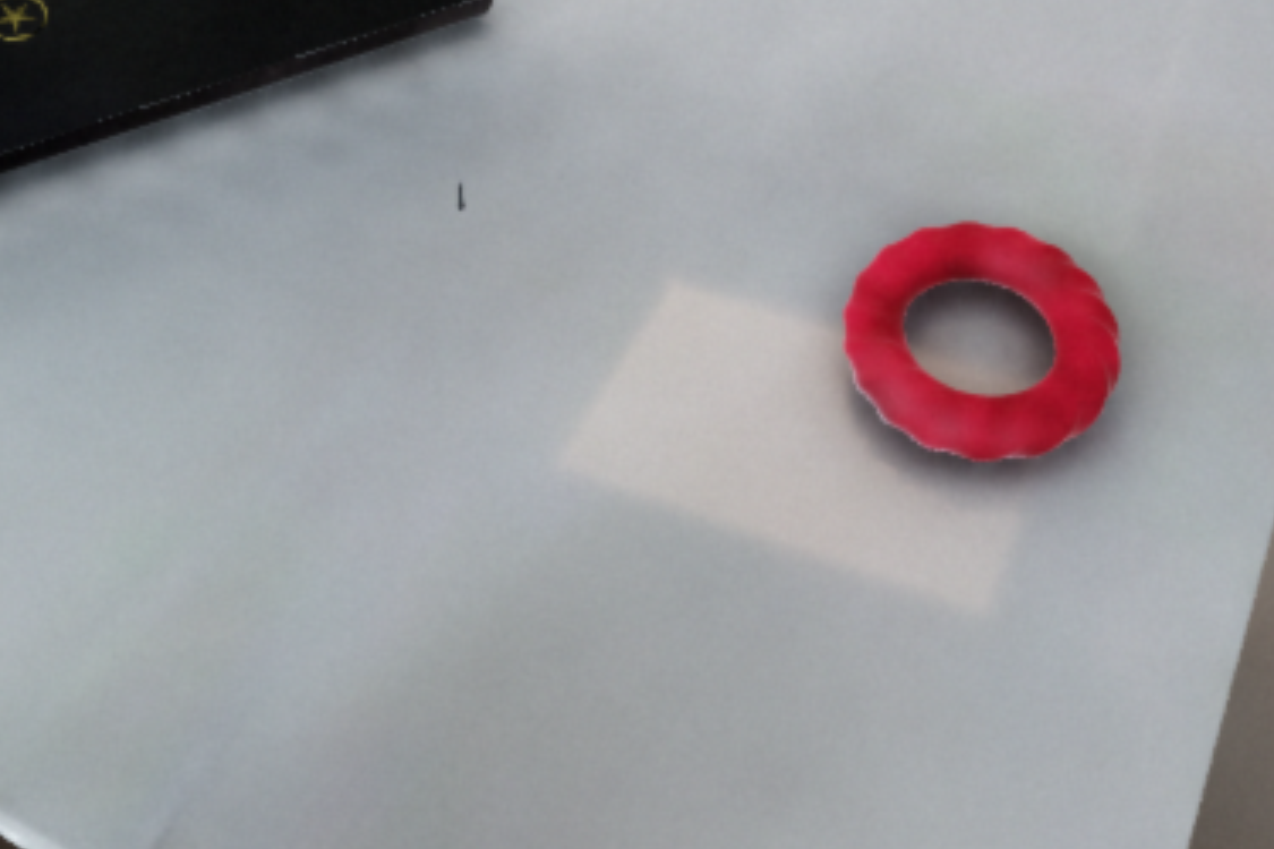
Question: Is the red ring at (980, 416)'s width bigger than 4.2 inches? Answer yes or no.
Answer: No.

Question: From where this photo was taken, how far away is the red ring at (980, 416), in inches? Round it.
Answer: 13 inches.

